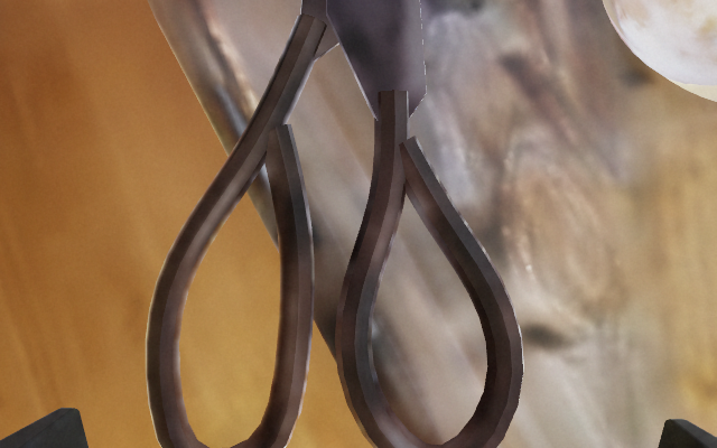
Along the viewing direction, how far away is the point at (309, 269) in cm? Roughly 12.6 centimetres.
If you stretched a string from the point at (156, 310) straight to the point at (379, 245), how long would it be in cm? Roughly 4.8 centimetres.
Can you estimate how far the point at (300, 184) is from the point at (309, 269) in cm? Roughly 1.8 centimetres.
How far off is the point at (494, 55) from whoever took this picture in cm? Roughly 18.5 centimetres.
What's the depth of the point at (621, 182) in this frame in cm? Roughly 17.9 centimetres.
